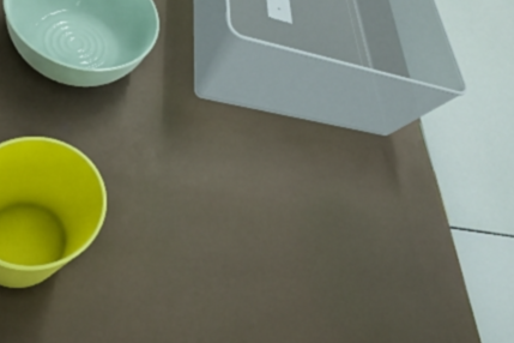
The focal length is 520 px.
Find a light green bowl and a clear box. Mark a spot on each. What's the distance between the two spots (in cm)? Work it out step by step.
Light green bowl: pixel (55, 4), depth ≈ 45.0 cm
Clear box: pixel (321, 29), depth ≈ 59.4 cm
Difference in the image plane ≈ 25.7 cm
Depth difference = 59.4 − 45.0 = 14.4 cm
Distance = √(difference in the image plane² + depth difference²) = √(25.7² + 14.4²) = 29.5 cm
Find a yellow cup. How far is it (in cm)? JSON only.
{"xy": [52, 192], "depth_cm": 34.4}
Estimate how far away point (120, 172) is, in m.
0.40
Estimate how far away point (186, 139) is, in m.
0.44
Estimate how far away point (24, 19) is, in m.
0.43
